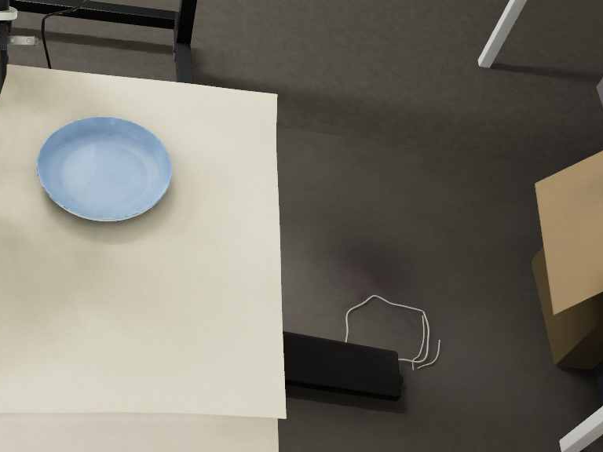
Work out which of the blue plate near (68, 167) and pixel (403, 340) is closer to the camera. blue plate near (68, 167)
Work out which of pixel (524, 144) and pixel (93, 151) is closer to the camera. pixel (93, 151)
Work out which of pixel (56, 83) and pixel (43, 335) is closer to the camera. pixel (43, 335)
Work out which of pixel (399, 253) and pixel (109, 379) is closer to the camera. pixel (109, 379)
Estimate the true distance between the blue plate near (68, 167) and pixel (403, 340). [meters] 1.14
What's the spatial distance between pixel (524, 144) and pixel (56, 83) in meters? 1.72
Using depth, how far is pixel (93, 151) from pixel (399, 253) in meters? 1.20
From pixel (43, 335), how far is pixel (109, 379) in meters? 0.10
